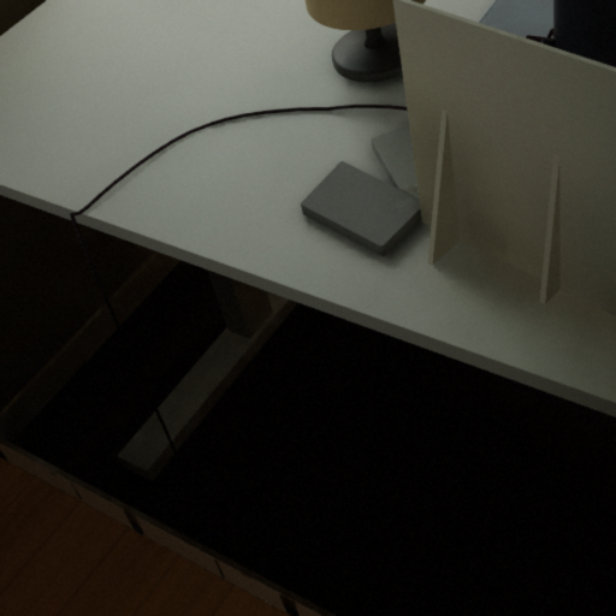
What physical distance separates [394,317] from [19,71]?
2.399ft

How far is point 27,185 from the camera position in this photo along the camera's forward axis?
123.1 centimetres

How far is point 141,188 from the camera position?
118.7cm

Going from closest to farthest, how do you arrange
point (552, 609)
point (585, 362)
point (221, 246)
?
point (585, 362) → point (221, 246) → point (552, 609)

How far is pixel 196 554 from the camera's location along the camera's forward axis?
1.648 meters

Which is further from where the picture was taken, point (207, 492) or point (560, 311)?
point (207, 492)

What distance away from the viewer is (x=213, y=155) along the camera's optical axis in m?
1.205

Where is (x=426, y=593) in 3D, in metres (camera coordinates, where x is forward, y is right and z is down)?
(1.581, 0.183, 0.440)

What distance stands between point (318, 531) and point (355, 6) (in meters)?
0.889

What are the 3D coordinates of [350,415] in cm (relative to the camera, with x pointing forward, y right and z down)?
(184.2, 7.7, 19.3)

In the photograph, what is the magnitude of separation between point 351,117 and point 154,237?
27.8 cm

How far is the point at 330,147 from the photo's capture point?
1.177 metres

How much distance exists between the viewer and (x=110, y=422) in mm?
1932

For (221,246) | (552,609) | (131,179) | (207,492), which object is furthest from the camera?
(207,492)

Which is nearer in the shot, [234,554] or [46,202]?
[46,202]

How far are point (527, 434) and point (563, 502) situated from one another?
0.143 meters

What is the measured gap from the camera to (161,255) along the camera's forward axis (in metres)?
2.148

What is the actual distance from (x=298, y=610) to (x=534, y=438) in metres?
0.499

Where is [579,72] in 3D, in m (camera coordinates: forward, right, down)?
(0.778, 0.206, -0.178)

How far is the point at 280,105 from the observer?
4.104ft

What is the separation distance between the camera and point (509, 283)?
0.982 meters

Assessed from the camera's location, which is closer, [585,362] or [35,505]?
[585,362]

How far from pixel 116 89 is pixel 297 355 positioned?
763mm
